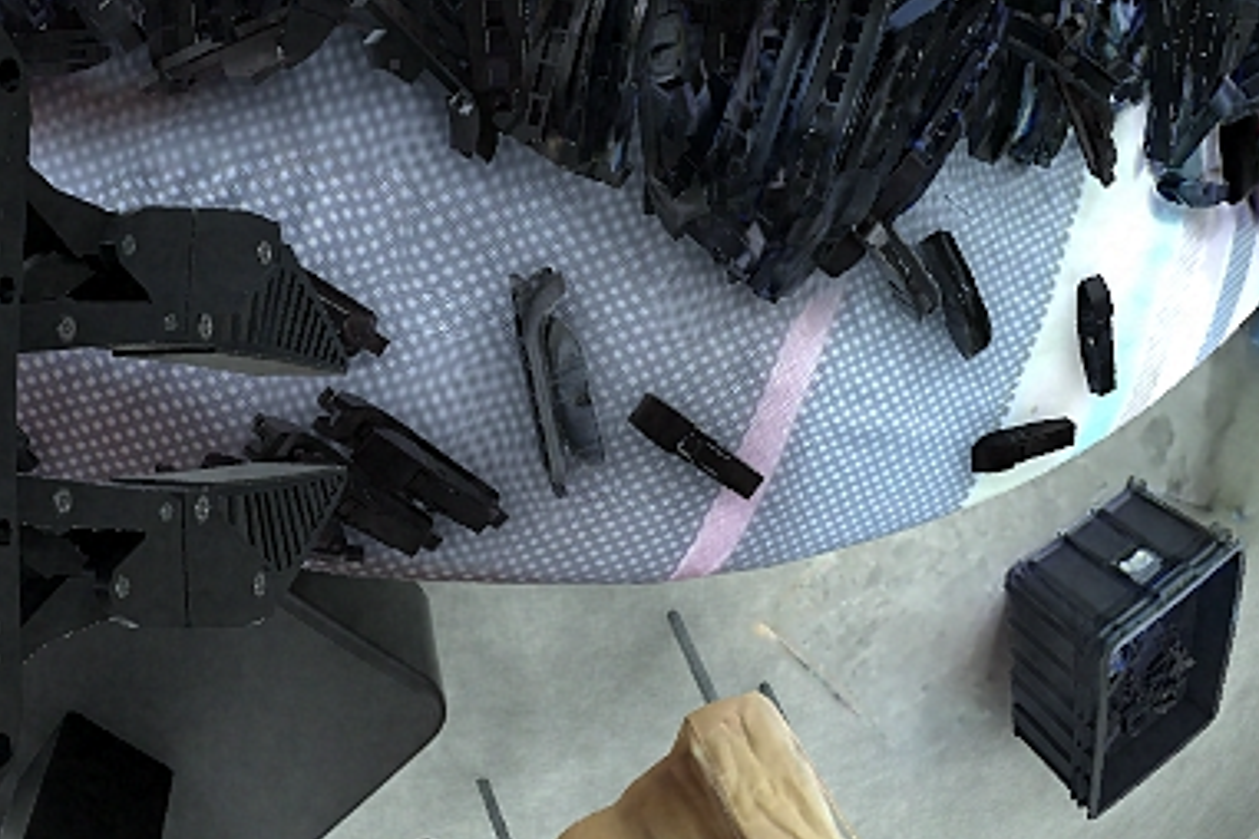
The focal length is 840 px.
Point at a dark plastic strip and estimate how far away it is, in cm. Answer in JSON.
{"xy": [530, 298], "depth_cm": 25.3}
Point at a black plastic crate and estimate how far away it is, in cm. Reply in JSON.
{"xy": [1078, 695], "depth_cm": 136.2}
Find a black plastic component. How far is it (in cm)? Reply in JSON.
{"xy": [649, 411], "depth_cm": 28.4}
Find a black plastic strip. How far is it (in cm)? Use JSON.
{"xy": [877, 100], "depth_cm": 23.5}
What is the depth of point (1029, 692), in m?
1.596
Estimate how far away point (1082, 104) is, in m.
0.260
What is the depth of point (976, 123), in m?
0.266
